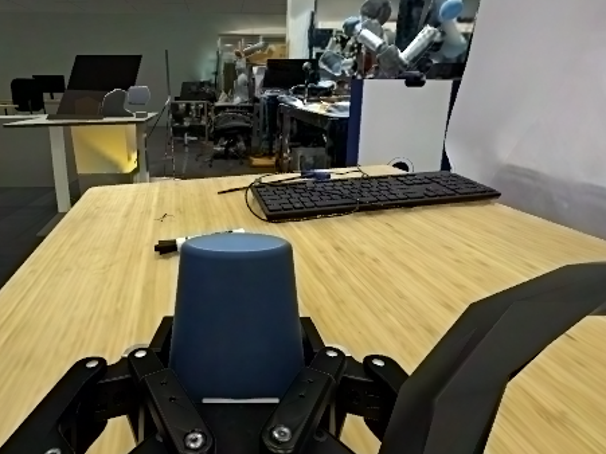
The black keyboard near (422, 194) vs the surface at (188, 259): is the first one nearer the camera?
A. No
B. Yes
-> A
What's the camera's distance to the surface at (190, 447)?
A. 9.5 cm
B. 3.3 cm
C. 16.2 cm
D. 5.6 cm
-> A
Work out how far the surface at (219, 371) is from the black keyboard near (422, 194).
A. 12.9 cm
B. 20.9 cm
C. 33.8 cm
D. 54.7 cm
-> D
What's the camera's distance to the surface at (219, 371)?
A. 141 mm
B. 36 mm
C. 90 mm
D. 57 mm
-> A
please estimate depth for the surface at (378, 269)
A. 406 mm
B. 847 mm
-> A
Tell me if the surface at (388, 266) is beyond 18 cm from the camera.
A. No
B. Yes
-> B
